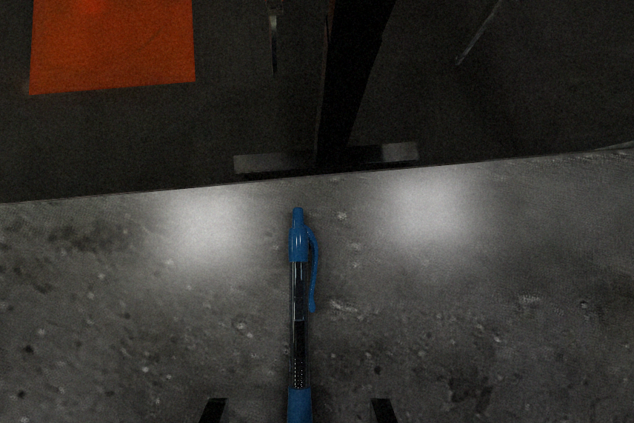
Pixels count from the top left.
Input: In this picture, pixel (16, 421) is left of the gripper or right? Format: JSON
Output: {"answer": "left"}
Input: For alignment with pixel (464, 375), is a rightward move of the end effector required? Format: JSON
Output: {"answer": true}
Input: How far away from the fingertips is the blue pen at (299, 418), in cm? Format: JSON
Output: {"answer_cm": 3.2}
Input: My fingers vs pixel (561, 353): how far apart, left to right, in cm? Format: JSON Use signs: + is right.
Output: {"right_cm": 13.3}
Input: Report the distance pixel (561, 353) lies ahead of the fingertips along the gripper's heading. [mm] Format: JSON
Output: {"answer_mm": 43}
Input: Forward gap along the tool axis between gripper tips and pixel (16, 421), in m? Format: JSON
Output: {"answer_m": 0.034}
